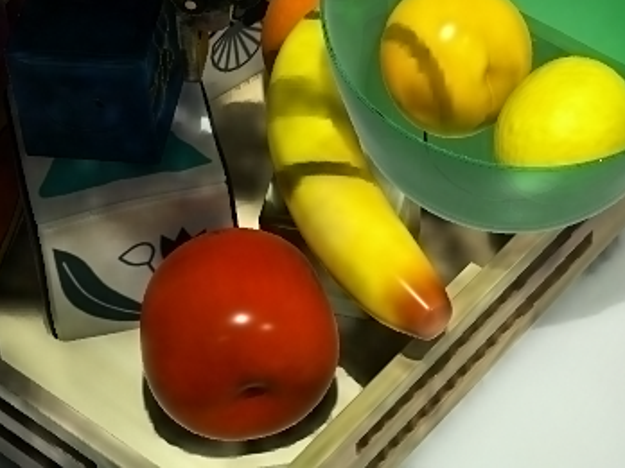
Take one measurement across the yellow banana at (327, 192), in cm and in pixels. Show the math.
Real size ≈ 3.5 cm
Edge pixels: (289, 210), (371, 174)
Size in the image = √((371 - 289)² + (210 - 174)²) = 90 px
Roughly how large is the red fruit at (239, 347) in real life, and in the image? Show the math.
Real size ≈ 8.1 cm
Edge pixels: (239, 227), (239, 441)
Size in the image = 441 - 227 = 214 px
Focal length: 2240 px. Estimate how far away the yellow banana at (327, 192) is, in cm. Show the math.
Depth = focal length · real size / size in the image = 2240 · 3.5 / 90 = 87.1 cm
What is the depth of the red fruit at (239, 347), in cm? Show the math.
Depth = focal length · real size / size in the image = 2240 · 8.1 / 214 = 84.8 cm
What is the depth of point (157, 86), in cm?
86.5
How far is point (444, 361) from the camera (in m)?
0.858
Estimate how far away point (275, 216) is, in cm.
88.1
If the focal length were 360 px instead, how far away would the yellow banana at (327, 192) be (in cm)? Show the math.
Depth = focal length · real size / size in the image = 360 · 3.5 / 90 = 14.0 cm
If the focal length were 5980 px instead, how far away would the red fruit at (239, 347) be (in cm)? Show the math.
Depth = focal length · real size / size in the image = 5980 · 8.1 / 214 = 226.3 cm
